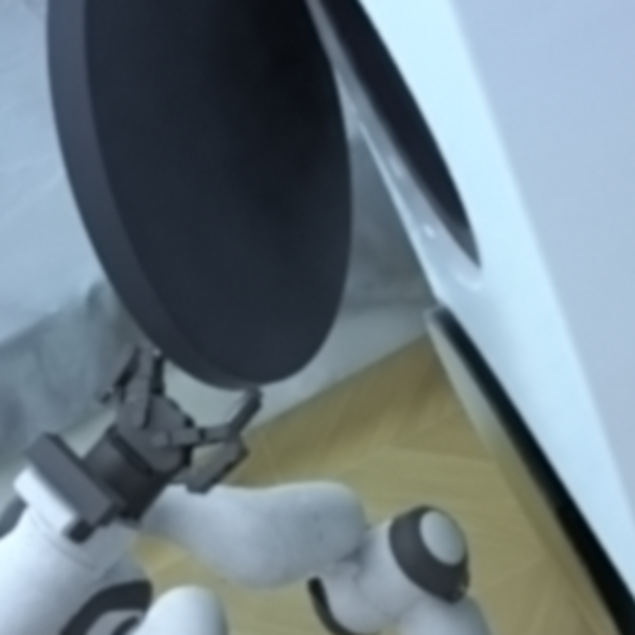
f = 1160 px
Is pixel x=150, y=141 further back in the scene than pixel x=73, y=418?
no
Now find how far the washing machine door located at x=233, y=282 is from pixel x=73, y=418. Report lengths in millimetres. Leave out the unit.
1278
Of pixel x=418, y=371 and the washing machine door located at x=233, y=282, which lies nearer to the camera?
washing machine door located at x=233, y=282
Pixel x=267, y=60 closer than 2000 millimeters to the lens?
yes
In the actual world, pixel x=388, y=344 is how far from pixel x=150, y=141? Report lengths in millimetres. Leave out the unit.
1481
